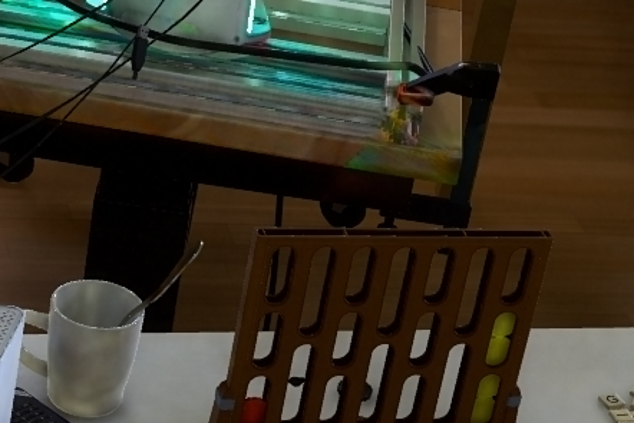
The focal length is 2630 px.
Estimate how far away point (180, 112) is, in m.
2.592
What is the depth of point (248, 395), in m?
2.384
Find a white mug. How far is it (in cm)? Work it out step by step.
Location: (82, 380)
Endpoints: (64, 411), (90, 279)
Span in the image = √((90 − 64)² + (411 − 279)²) = 135 px
Actual span ≈ 11.8 cm
Depth = focal length × actual span / span in the image = 2630 × 11.8 / 135 = 229.9 cm
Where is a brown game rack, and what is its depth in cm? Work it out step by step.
Location: (355, 370)
Endpoints: (228, 368), (519, 370)
Span in the image = √((519 − 228)² + (370 − 368)²) = 291 px
Actual span ≈ 26.1 cm
Depth = focal length × actual span / span in the image = 2630 × 26.1 / 291 = 235.9 cm
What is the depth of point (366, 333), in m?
2.210
